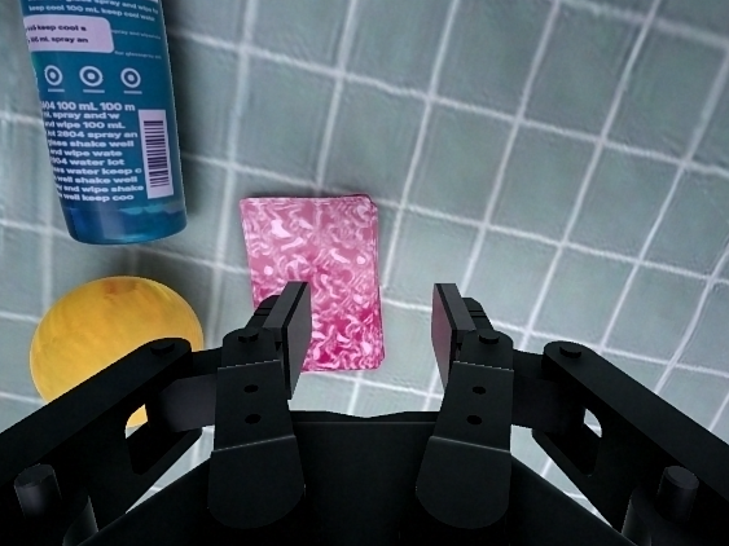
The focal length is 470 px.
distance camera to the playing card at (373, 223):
21.1cm
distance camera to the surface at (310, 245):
21.2cm
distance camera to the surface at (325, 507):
6.9cm
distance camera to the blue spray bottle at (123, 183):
17.4cm
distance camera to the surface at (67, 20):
15.5cm
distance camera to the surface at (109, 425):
9.1cm
